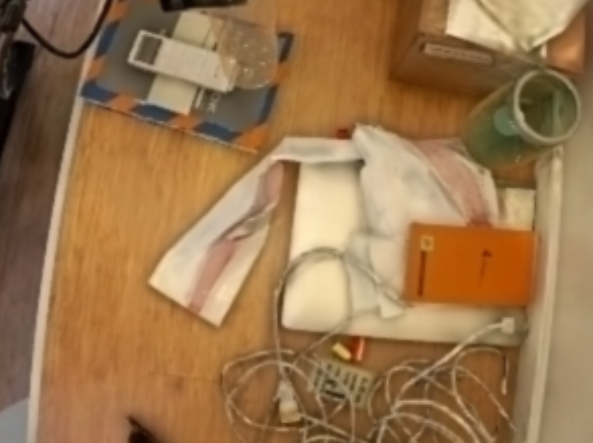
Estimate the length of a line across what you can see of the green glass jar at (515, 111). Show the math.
Real size ≈ 9.2 cm
Edge pixels: (501, 87), (542, 155)
Size in pixels = √((542 - 501)² + (155 - 87)²) = 79 px
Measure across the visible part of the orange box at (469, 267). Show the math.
Real size ≈ 9.4 cm
Edge pixels: (467, 303), (472, 226)
Size in pixels = √((472 - 467)² + (303 - 226)²) = 77 px
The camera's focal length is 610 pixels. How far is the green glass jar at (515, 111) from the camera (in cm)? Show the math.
Distance from the camera = focal length · real size / size in pixels = 610 · 9.2 / 79 = 71.0 cm
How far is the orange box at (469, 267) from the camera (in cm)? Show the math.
Distance from the camera = focal length · real size / size in pixels = 610 · 9.4 / 77 = 74.5 cm
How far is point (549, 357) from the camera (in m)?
0.69
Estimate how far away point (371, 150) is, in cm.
73.1
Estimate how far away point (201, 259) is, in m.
0.70
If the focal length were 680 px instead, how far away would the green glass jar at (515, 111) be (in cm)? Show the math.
Distance from the camera = focal length · real size / size in pixels = 680 · 9.2 / 79 = 79.2 cm
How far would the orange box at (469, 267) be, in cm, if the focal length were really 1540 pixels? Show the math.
Distance from the camera = focal length · real size / size in pixels = 1540 · 9.4 / 77 = 188.0 cm
